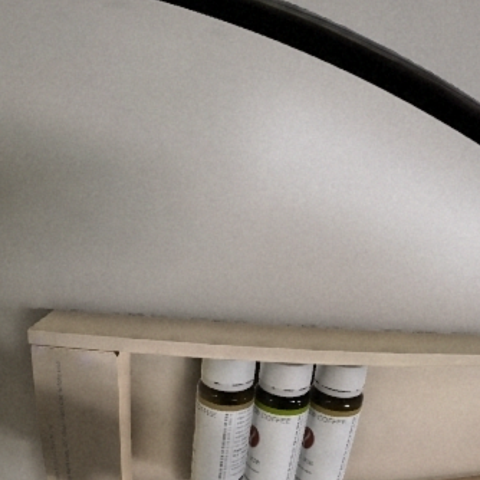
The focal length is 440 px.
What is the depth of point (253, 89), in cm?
16.2
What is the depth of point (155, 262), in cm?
17.9
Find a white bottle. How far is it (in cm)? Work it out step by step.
Position in the image: (220, 443)
Edges: (194, 441), (248, 446)
Span in the image = sqrt((248 - 194)^2 + (446 - 441)^2) = 54 px
Actual span ≈ 2.3 cm
Depth = focal length * actual span / span in the image = 440 * 2.3 / 54 = 18.7 cm
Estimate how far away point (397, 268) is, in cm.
18.1
